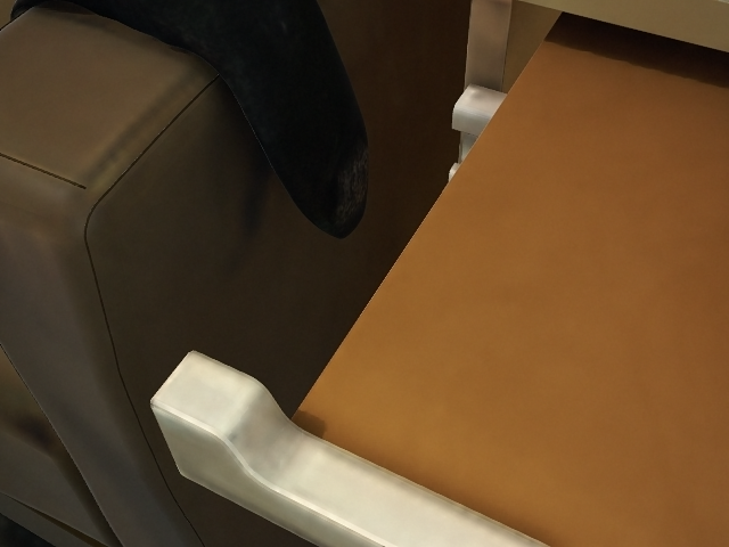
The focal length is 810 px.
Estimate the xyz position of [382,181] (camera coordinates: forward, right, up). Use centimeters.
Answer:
(54.4, 1.2, 6.1)

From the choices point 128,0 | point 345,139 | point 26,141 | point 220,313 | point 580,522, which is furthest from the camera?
point 220,313

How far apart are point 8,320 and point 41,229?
95mm

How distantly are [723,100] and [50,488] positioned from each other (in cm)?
52.5

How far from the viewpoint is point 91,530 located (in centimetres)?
63.7

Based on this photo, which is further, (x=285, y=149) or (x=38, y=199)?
(x=285, y=149)

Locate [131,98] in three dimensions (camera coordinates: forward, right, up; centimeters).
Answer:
(31.9, -9.1, 6.9)

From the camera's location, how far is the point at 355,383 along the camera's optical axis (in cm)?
23.6

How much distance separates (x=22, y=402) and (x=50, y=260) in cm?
25.0

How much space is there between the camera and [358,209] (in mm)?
397

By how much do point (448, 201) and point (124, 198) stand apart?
121mm

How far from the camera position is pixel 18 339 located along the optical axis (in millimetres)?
383

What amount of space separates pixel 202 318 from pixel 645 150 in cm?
21.8

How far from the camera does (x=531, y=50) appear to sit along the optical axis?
384mm

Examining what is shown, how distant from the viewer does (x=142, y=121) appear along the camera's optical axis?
12.33 inches

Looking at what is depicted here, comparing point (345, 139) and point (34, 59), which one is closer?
point (34, 59)

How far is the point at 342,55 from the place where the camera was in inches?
16.81

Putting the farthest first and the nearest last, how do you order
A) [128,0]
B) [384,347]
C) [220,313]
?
[220,313]
[128,0]
[384,347]

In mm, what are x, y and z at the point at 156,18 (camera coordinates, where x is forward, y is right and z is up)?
(329, -84, 103)

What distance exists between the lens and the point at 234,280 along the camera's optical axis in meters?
0.408

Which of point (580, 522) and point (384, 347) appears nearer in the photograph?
point (580, 522)

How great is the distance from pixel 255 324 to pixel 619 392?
260 millimetres

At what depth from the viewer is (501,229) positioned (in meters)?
0.273
